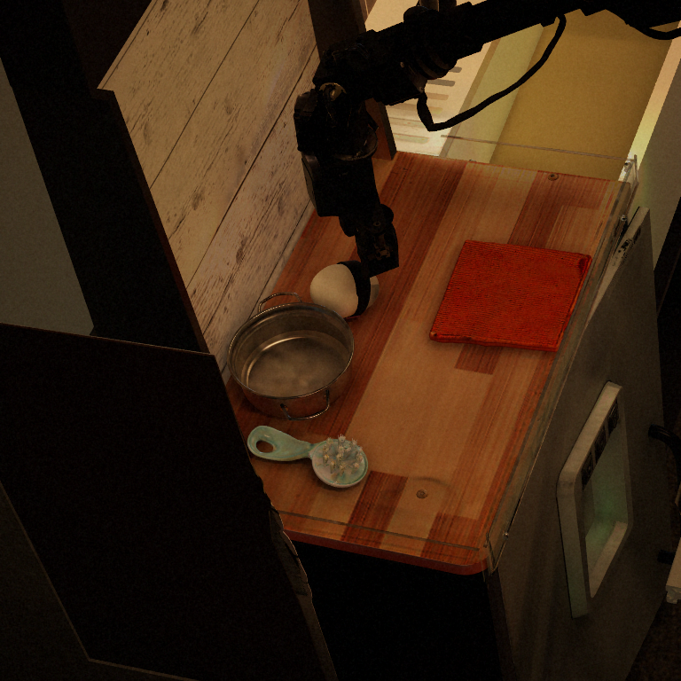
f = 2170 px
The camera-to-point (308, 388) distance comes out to 1.6 m.
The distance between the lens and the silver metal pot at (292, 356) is 1.6 m.
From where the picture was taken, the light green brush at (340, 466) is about 1.5 m away.
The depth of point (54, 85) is 1.3 m.
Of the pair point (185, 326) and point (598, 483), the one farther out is point (598, 483).
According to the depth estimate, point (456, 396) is 1.6 m from the camera.
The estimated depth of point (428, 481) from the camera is 1.5 m.
